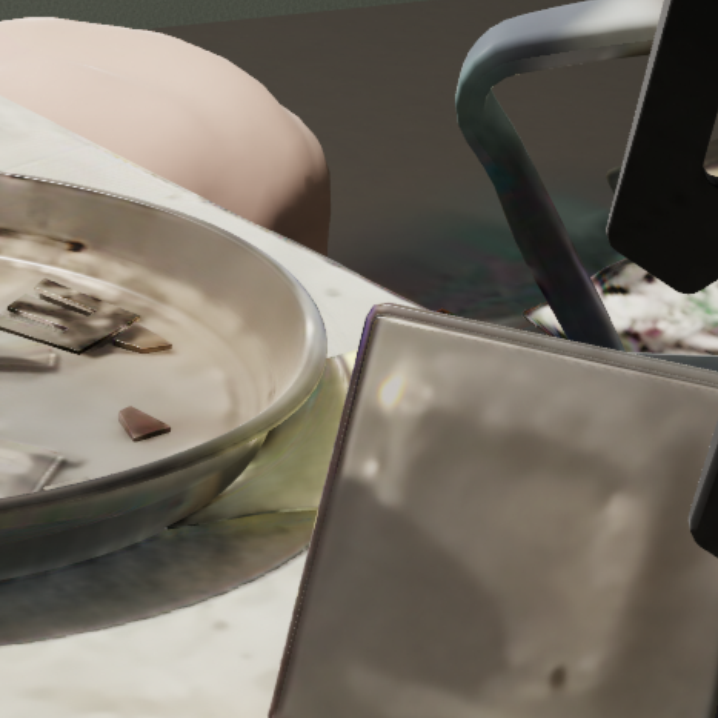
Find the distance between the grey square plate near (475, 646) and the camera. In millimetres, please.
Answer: I'd say 502 mm.
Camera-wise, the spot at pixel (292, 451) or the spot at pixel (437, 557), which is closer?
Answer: It's the spot at pixel (437, 557).
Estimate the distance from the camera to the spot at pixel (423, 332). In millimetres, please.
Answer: It's roughly 512 mm from the lens.
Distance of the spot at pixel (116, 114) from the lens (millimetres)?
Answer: Depth: 2290 mm.
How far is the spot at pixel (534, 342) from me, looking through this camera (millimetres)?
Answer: Somewhere near 509 mm.
